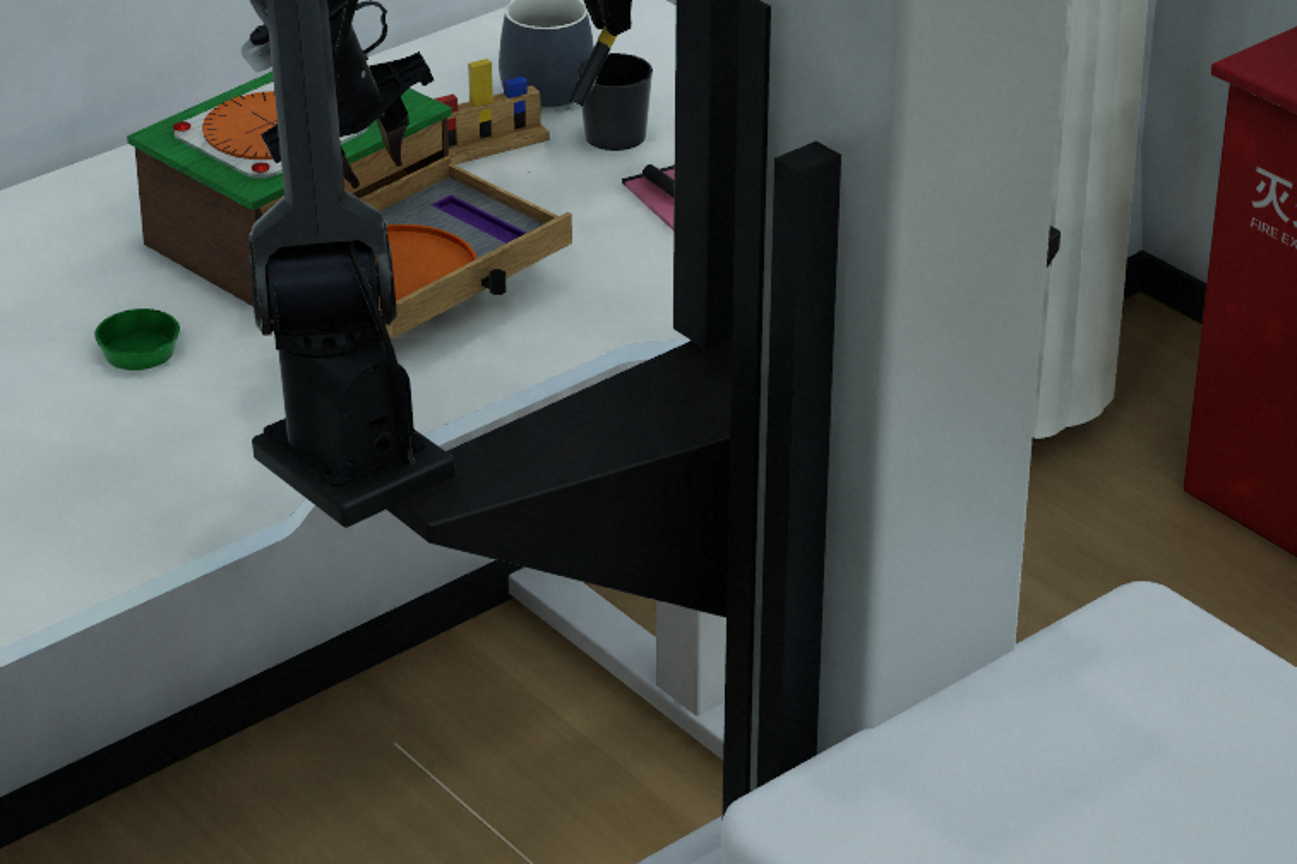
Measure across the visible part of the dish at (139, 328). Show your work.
Physical size: about 6.9 cm
Edges: (96, 339), (176, 339)
Size in the image = 176 - 96 = 80 px
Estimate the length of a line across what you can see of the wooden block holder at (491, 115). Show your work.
Physical size: about 9.2 cm
Edges: (477, 61), (501, 152)
Size in the image = sqrt((501 - 477)^2 + (152 - 61)^2) = 94 px
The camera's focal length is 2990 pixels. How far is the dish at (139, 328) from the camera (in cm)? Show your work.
Depth = focal length * physical size / size in the image = 2990 * 6.9 / 80 = 257.9 cm
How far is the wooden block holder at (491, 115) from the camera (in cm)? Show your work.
Depth = focal length * physical size / size in the image = 2990 * 9.2 / 94 = 292.6 cm
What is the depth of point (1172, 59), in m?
3.782
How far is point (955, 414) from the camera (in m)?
2.027
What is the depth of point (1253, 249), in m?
3.341
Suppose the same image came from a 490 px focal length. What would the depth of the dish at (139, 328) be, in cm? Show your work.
Depth = focal length * physical size / size in the image = 490 * 6.9 / 80 = 42.3 cm
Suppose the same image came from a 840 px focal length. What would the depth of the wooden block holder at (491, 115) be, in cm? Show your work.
Depth = focal length * physical size / size in the image = 840 * 9.2 / 94 = 82.2 cm
